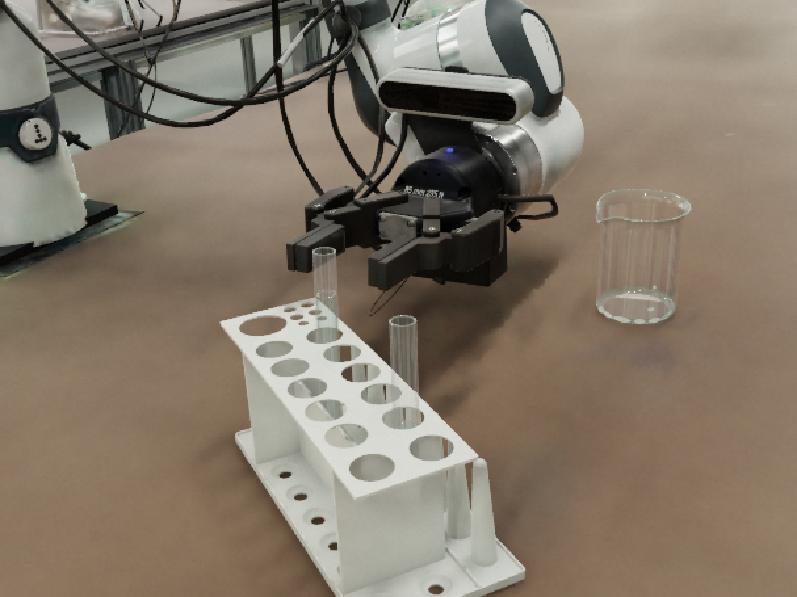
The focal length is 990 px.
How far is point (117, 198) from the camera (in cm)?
119.1
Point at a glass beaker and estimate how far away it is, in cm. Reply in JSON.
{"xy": [641, 289], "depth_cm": 82.6}
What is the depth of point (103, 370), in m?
0.807
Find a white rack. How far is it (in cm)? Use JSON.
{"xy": [391, 543], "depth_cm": 55.4}
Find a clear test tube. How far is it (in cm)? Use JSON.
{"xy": [327, 327], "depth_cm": 63.2}
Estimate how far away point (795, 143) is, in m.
1.285
